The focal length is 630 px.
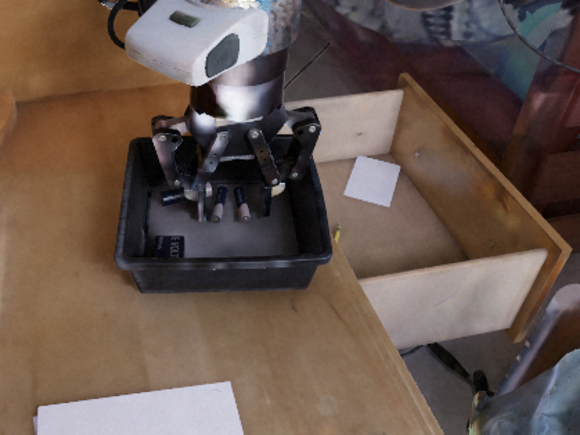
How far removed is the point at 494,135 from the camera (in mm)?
1536

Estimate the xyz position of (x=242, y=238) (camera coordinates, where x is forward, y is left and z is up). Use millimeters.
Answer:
(571, 43, -20)

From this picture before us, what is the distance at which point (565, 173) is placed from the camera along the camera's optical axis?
145.1 centimetres

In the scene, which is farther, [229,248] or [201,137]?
[229,248]

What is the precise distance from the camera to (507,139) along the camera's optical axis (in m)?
1.50

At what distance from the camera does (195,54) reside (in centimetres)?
39.5

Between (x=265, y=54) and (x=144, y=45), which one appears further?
(x=265, y=54)

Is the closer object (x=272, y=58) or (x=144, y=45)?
(x=144, y=45)

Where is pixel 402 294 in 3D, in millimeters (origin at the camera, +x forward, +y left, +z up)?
(644, -109, -77)

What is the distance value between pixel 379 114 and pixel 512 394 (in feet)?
1.58

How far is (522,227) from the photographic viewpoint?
0.71 metres

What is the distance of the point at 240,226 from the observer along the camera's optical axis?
0.58 metres

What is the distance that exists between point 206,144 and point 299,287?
0.462 feet

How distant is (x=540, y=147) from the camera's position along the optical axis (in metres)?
1.41

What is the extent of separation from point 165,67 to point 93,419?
241mm

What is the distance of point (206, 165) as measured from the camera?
0.53m

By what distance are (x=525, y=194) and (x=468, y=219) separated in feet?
2.50
